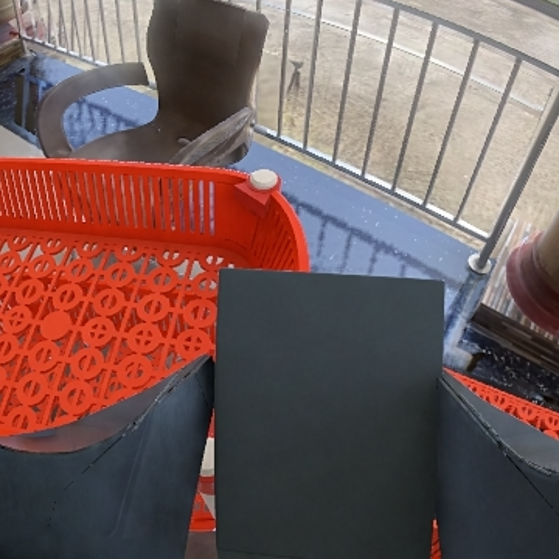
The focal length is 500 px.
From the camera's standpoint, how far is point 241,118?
1062 mm

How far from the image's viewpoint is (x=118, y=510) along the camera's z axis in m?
0.083

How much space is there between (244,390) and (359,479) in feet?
0.127

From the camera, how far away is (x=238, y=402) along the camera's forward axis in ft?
0.434

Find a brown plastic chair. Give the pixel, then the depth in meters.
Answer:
(199, 73), 1.237 meters

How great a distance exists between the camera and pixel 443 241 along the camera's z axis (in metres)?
1.603

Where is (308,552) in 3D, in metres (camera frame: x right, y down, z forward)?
(0.006, 0.073, 0.120)

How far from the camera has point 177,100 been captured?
133.6 cm

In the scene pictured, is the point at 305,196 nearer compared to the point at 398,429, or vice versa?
the point at 398,429

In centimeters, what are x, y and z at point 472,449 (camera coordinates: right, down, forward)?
(3.9, 3.5, 9.4)

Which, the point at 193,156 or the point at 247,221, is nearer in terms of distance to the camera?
the point at 247,221

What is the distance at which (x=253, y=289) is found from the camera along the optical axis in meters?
0.139

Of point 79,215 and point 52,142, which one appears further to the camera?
point 52,142

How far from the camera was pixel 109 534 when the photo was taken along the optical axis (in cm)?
7.8

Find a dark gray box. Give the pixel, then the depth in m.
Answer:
(345, 556), 0.119 m

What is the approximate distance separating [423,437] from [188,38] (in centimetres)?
127.1

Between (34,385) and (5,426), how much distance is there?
33 millimetres

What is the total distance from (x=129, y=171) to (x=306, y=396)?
26.0 cm

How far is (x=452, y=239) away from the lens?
1.611 m
